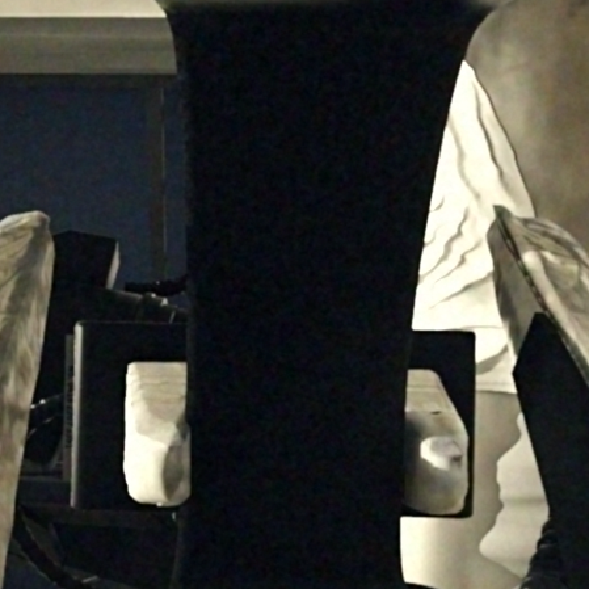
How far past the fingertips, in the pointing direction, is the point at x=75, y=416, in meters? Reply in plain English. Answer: The remaining forward travel before the fingers are even with the point at x=75, y=416 is 0.025 m.
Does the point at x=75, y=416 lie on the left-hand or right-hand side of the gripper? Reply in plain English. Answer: The side of the gripper that the point at x=75, y=416 is on is the left.
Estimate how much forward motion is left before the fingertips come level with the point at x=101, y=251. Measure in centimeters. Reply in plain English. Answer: To be level with the point at x=101, y=251, the gripper must still advance 14.0 cm.
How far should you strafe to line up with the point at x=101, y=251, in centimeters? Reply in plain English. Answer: To line the gripper up with the point at x=101, y=251, it needs to move 4.8 cm left.
